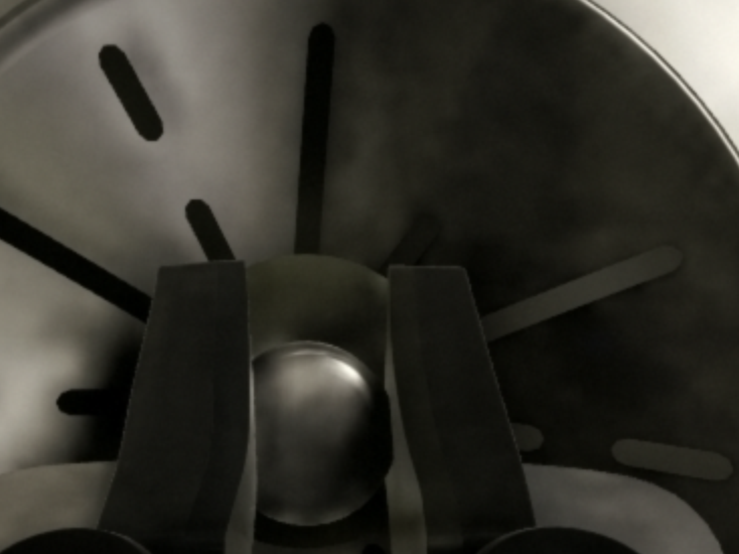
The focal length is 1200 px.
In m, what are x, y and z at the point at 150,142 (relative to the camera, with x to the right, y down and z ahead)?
(-0.020, -0.012, 0.107)

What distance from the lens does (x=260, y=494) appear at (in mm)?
96

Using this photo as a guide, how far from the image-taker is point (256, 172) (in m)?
0.111

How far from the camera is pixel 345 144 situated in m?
0.110

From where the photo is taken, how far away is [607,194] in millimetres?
108

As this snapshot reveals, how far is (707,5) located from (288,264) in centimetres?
6.2

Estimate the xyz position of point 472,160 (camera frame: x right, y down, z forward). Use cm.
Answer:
(0.9, -1.1, 11.0)

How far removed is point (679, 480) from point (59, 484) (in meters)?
0.055

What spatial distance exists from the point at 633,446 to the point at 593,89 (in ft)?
0.105

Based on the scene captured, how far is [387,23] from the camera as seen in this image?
0.342ft

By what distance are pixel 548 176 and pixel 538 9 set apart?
0.015m

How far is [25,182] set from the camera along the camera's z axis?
0.338 ft

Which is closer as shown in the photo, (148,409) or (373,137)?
(148,409)

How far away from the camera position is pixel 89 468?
83 mm

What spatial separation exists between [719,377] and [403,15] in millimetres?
42

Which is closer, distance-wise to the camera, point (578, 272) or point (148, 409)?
point (148, 409)

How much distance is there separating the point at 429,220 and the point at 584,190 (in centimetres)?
1.5

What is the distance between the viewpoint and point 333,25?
0.342ft

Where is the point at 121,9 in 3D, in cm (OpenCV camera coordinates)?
(-2.1, -2.3, 10.0)

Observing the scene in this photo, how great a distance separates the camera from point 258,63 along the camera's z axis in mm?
106
